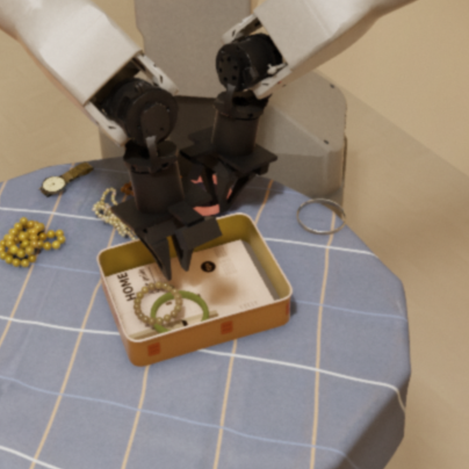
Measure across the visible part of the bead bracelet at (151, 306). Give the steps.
Actual span ≈ 5.9 cm
Opposite edges: (137, 315), (178, 291)
Span in the image = √((178 - 137)² + (315 - 291)²) = 48 px
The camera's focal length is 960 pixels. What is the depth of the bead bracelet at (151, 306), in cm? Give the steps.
Depth = focal length × actual span / span in the image = 960 × 5.9 / 48 = 118.0 cm
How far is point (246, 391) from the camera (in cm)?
107.9
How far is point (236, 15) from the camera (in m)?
1.477
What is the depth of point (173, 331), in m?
1.093
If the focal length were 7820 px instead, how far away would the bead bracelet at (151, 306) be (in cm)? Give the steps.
Depth = focal length × actual span / span in the image = 7820 × 5.9 / 48 = 961.2 cm
